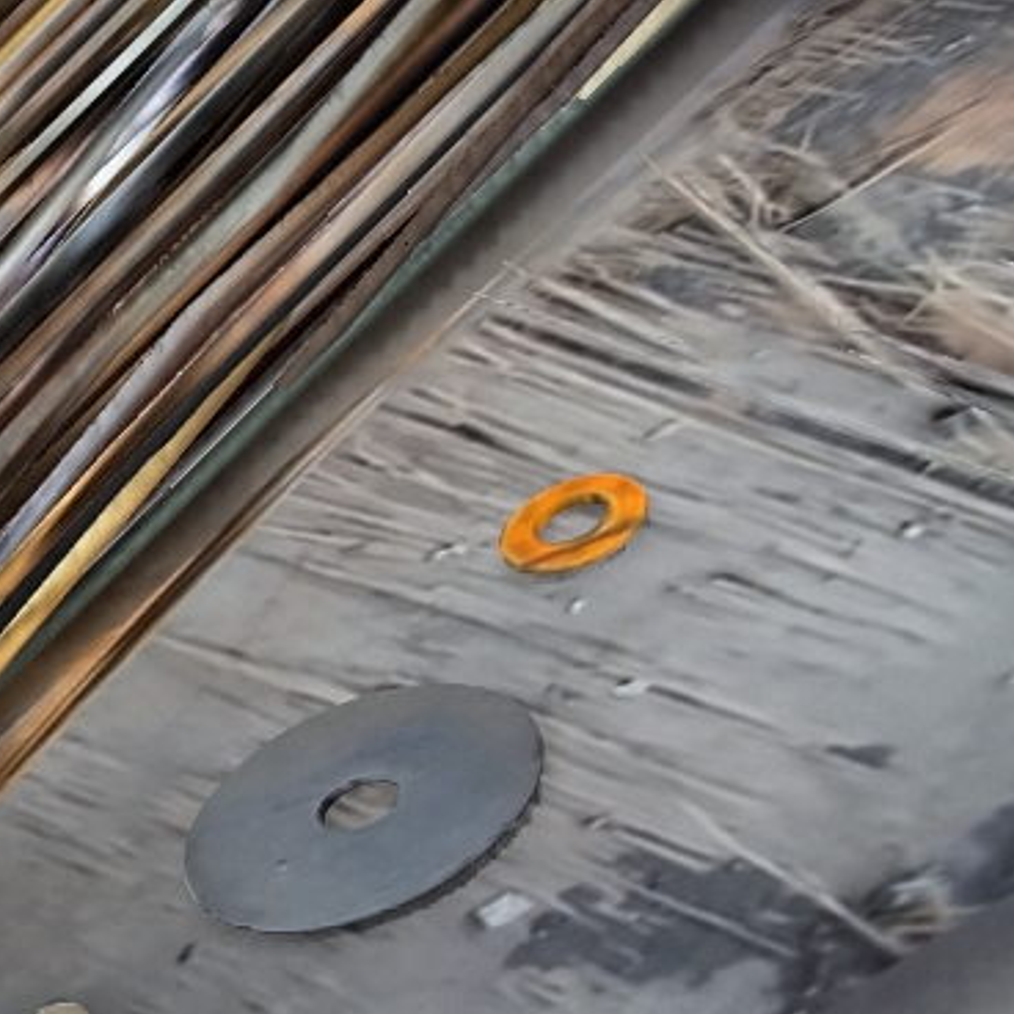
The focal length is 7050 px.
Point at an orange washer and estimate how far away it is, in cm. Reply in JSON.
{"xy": [549, 560], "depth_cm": 177.2}
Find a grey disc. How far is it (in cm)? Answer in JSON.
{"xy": [304, 866], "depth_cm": 170.5}
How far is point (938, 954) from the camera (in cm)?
158.5
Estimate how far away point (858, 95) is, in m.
1.92
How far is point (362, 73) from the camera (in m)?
1.90
